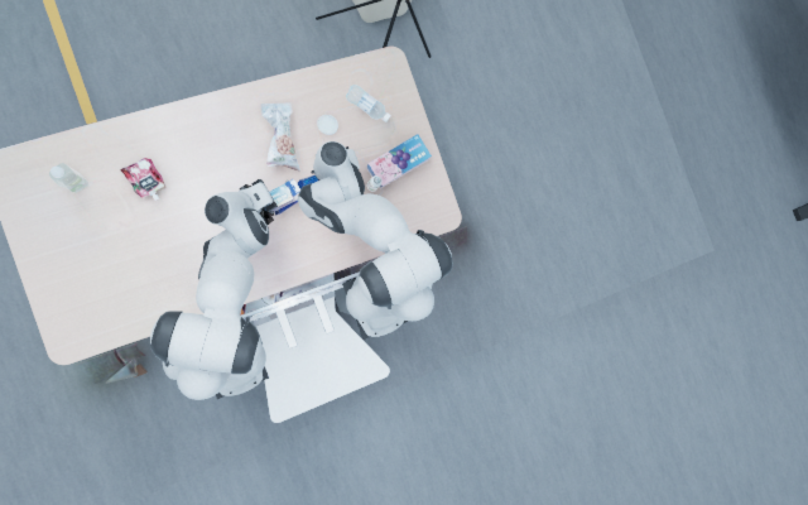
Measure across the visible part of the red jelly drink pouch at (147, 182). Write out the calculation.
Real size ≈ 11.4 cm
Endpoints: (134, 162), (155, 194)
Size in pixels = √((155 − 134)² + (194 − 162)²) = 38 px
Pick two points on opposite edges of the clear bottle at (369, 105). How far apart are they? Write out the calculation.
Real size ≈ 14.8 cm
Endpoints: (348, 90), (384, 115)
Size in pixels = √((384 − 348)² + (115 − 90)²) = 44 px
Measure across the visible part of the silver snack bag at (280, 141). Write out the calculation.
Real size ≈ 21.5 cm
Endpoints: (277, 103), (283, 166)
Size in pixels = √((283 − 277)² + (166 − 103)²) = 63 px
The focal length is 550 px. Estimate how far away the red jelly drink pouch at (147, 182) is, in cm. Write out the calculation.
Depth = focal length × real size / size in pixels = 550 × 11.4 / 38 = 165.0 cm
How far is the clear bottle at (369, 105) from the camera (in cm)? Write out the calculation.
Depth = focal length × real size / size in pixels = 550 × 14.8 / 44 = 185.0 cm
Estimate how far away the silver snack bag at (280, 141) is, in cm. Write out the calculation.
Depth = focal length × real size / size in pixels = 550 × 21.5 / 63 = 187.7 cm
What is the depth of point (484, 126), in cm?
279.3
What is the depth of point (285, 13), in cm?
262.4
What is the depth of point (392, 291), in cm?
119.7
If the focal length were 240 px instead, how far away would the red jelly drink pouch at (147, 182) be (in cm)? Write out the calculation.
Depth = focal length × real size / size in pixels = 240 × 11.4 / 38 = 72.0 cm
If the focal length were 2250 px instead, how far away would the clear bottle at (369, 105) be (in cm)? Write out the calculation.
Depth = focal length × real size / size in pixels = 2250 × 14.8 / 44 = 756.8 cm
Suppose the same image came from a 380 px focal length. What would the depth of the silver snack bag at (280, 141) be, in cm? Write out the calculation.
Depth = focal length × real size / size in pixels = 380 × 21.5 / 63 = 129.7 cm
